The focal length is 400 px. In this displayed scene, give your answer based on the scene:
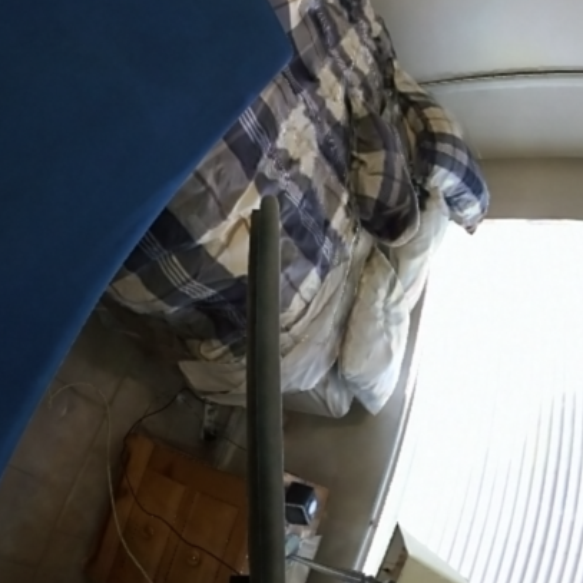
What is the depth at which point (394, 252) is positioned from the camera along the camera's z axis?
4.319 ft

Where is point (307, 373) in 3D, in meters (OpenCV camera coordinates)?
(0.042, 0.214, 1.032)

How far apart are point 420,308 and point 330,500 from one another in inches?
34.47

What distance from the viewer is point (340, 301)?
1.062 meters

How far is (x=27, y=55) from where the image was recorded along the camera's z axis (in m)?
0.214

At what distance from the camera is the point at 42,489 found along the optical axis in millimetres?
971

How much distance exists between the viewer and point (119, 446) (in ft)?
4.113

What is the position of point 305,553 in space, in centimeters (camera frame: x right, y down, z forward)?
(5.7, 83.9, 108.7)

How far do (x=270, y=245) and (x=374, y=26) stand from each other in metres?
1.610

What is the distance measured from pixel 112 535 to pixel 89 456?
285 mm

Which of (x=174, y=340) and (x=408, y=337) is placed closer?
(x=174, y=340)

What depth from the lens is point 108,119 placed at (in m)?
0.280

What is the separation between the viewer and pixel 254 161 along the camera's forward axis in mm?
729

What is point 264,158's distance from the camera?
752 millimetres

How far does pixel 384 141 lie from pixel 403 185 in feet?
0.517

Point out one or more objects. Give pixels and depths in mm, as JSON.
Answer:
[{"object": "white pillow", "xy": [387, 328], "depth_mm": 1115}, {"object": "plaid pillow", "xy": [365, 176], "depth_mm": 1122}]

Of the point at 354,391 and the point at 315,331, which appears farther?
the point at 354,391

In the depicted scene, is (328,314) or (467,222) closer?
(328,314)
